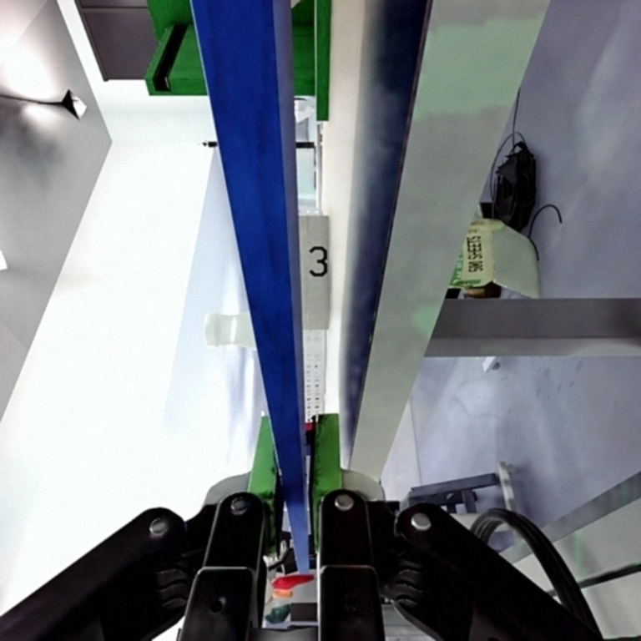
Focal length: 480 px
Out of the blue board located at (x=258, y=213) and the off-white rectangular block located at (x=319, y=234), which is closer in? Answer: the blue board
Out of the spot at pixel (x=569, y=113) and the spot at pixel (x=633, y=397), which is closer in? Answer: the spot at pixel (x=633, y=397)
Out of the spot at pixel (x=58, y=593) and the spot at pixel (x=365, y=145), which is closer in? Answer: the spot at pixel (x=58, y=593)
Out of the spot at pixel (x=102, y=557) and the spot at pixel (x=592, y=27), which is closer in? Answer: the spot at pixel (x=102, y=557)
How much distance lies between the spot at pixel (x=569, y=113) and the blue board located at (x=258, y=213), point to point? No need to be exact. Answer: 79 inches
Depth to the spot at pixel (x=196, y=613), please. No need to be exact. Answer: 3 inches
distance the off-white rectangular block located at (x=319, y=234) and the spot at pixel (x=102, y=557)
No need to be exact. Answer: 15 inches
